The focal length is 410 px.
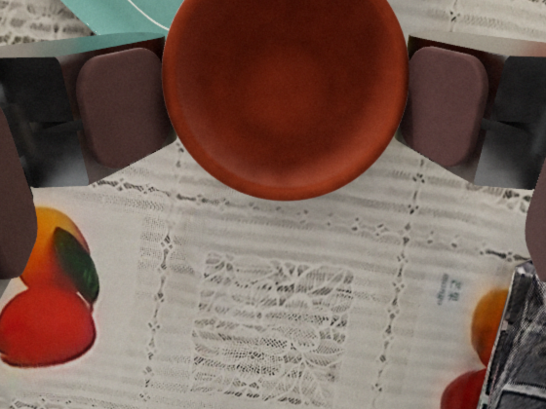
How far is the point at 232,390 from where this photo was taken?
22.8cm

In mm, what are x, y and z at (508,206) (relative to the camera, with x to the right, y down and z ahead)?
(123, 1, 215)

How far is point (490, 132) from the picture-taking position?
0.335 ft

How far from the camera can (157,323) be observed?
0.735ft

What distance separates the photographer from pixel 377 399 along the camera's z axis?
0.23 m

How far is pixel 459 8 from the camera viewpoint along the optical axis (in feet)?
0.67

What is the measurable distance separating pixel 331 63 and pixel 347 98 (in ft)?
0.05

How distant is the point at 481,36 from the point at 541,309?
0.497ft

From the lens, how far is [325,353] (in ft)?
0.74

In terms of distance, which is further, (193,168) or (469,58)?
(193,168)

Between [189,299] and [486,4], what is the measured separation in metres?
0.21

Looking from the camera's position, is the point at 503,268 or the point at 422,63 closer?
the point at 422,63

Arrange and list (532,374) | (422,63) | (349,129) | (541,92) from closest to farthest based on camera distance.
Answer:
(541,92)
(422,63)
(349,129)
(532,374)

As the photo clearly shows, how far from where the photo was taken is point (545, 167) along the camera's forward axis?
0.08m

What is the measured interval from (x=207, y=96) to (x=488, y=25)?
0.15 metres

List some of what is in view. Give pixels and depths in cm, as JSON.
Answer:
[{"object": "small reddish-brown bowl", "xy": [313, 46], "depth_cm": 14.7}]

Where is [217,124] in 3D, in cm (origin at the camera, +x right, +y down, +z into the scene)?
(-1.9, -2.8, 14.2)

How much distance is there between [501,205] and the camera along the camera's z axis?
21.5cm
